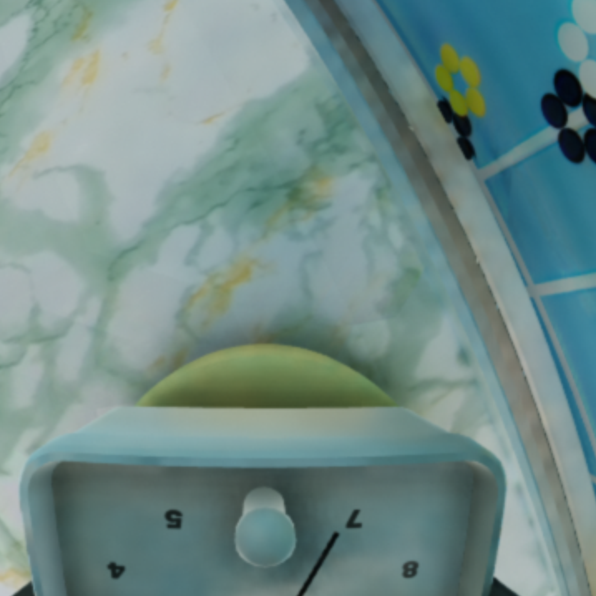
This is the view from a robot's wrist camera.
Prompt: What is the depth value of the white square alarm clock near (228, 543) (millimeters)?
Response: 80 millimeters

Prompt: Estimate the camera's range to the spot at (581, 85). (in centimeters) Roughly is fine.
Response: 13 centimeters

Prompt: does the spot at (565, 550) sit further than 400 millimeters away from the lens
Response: No

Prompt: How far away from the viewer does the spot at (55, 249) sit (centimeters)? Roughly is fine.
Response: 16 centimeters

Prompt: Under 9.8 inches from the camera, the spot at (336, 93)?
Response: Yes

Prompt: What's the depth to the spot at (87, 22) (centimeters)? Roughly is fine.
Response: 16 centimeters

